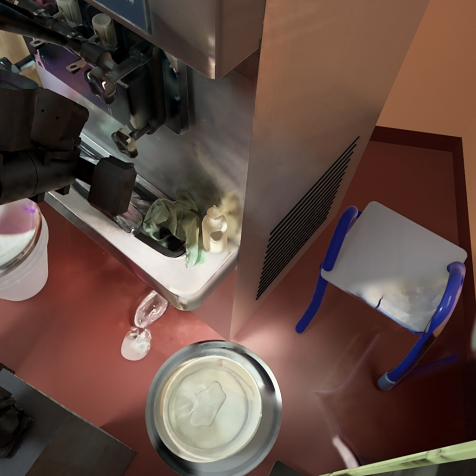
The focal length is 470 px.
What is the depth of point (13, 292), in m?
1.419
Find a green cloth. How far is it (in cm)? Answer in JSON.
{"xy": [184, 216], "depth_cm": 89.0}
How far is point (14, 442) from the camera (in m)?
0.706
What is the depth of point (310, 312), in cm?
145.4
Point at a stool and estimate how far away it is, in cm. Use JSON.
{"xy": [432, 268], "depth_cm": 130.1}
